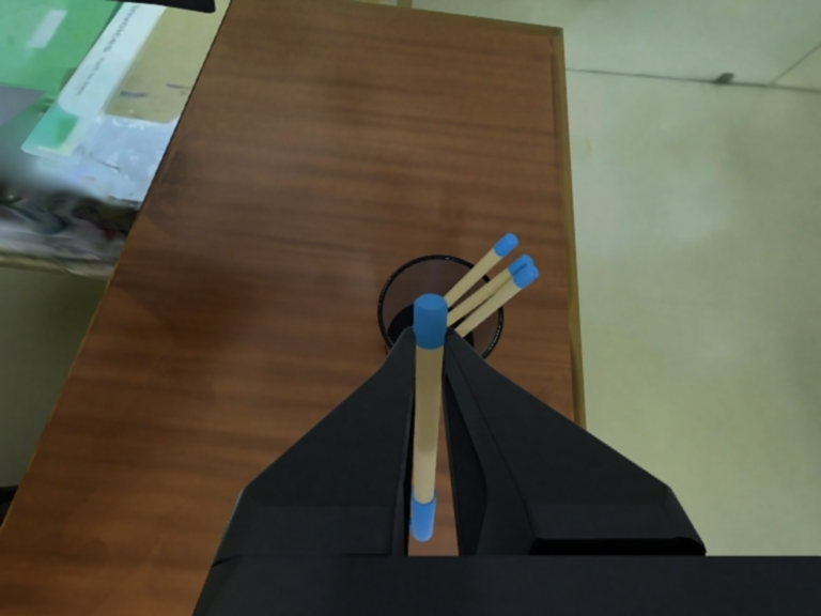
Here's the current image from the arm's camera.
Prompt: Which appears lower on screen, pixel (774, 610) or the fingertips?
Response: pixel (774, 610)

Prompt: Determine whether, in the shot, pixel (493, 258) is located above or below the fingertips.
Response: above

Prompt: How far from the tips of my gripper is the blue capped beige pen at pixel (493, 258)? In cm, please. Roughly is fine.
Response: 14

